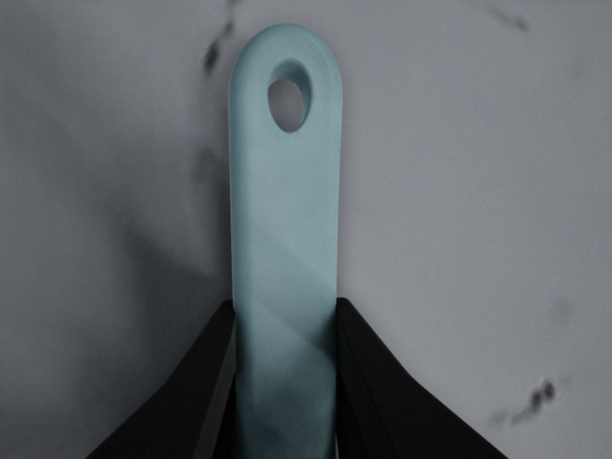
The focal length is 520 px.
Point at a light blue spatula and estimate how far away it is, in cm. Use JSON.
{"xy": [274, 258], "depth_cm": 9.8}
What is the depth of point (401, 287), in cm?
12.7
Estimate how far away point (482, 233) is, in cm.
13.0
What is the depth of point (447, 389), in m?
0.125
